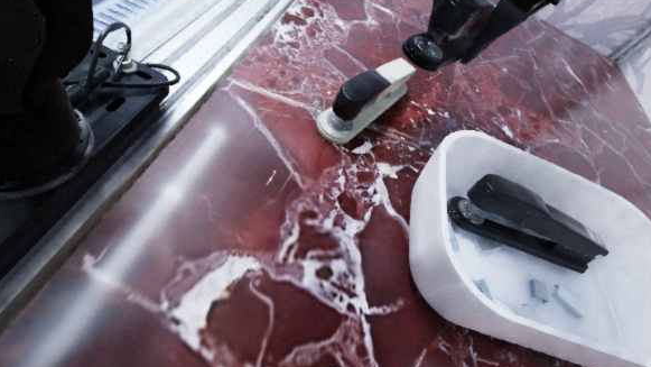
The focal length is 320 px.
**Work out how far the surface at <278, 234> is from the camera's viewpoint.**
0.238 m

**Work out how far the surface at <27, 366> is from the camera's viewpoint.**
0.152 m

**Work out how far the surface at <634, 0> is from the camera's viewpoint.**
0.778 m

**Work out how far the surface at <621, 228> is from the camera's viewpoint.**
0.322 m

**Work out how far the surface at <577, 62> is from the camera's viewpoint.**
0.710 m

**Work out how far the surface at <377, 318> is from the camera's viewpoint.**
0.228 m

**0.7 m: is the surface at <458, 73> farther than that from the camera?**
no

